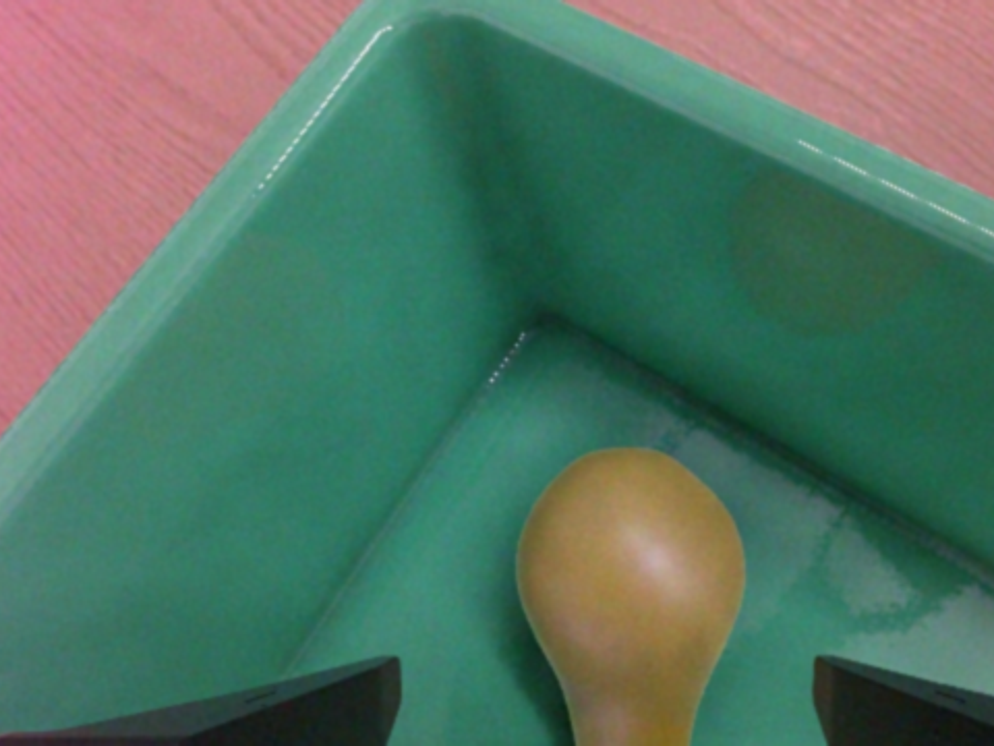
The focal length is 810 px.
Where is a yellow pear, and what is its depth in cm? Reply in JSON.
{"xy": [630, 633], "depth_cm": 19.5}
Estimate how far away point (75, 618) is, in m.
0.17
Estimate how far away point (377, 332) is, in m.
0.21
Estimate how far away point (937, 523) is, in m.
0.25
